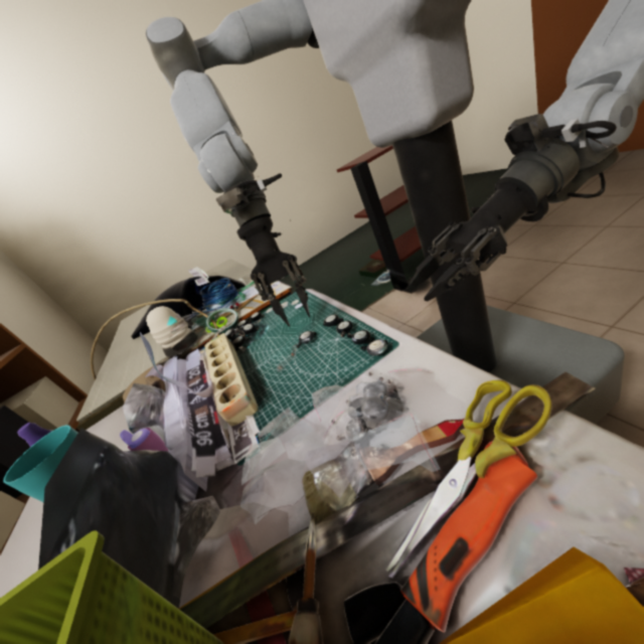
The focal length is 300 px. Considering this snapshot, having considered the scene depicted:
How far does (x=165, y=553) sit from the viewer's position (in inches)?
12.51

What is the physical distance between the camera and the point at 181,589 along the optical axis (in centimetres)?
30.3

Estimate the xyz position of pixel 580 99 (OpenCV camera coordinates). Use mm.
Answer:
(308, -266, 355)

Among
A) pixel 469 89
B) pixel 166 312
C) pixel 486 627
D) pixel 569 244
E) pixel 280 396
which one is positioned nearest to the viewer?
pixel 486 627

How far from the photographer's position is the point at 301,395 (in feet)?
1.566

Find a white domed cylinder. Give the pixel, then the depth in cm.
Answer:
(173, 332), 73.6 cm

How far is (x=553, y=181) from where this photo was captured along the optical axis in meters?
0.375

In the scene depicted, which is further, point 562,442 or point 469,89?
point 469,89

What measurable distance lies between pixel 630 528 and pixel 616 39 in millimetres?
528

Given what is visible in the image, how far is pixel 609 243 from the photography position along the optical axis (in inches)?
62.51

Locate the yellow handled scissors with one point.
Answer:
(434, 515)

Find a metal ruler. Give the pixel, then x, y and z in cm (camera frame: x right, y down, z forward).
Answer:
(368, 506), at (4.5, 17.9, 28.8)

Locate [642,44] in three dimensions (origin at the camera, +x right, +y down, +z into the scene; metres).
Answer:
(0.365, -0.316, 0.339)

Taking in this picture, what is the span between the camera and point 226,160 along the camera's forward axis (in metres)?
0.499

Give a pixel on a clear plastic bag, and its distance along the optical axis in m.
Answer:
[335, 469], 0.317 m

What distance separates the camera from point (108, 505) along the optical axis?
29.7 centimetres

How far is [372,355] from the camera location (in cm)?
46.8

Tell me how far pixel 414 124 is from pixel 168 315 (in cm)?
68.6

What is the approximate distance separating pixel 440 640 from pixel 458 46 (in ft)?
2.640

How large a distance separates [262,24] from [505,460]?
912mm

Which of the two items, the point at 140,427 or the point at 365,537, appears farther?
the point at 140,427
